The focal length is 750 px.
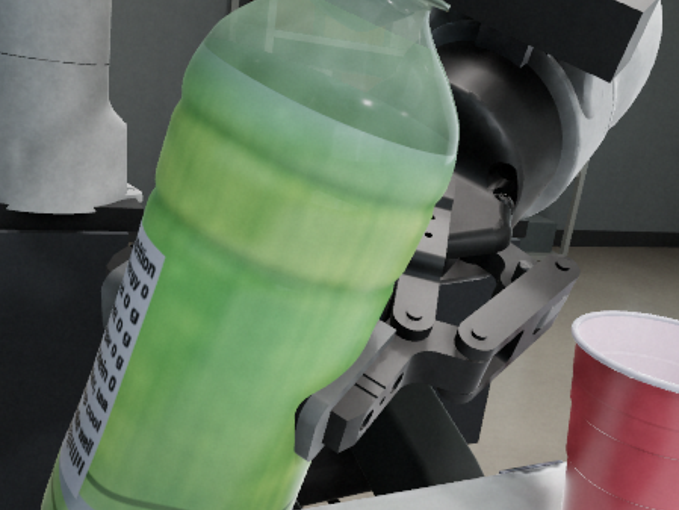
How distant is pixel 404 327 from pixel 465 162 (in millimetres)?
85

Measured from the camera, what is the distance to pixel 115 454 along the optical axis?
0.185 m

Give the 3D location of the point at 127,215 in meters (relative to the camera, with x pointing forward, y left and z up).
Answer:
(0.786, 0.212, 0.039)

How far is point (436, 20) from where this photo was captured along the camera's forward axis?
303mm

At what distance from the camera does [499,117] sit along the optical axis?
0.839 ft

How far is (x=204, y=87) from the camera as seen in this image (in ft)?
0.531

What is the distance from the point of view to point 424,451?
834 mm

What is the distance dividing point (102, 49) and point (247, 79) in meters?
0.654

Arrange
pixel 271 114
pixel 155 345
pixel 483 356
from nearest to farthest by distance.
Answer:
pixel 271 114, pixel 155 345, pixel 483 356

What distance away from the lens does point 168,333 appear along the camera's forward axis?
6.79 inches

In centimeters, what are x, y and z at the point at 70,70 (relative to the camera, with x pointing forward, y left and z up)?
(73.0, 24.8, 17.0)

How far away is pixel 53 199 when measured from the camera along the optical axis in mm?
745

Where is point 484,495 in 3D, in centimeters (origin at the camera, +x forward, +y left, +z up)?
(39.6, -7.8, -13.0)

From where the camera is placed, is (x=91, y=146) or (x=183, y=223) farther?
(x=91, y=146)

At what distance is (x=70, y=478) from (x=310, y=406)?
0.067 m

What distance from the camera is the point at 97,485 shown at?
0.188m

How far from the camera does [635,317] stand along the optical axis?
0.365m

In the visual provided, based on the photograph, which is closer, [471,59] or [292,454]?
[292,454]

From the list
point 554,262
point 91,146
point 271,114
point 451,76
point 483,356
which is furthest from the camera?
point 91,146

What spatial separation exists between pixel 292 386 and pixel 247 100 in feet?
0.216

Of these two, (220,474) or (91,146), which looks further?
(91,146)

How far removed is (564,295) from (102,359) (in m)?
0.138

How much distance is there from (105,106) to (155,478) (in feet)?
2.151
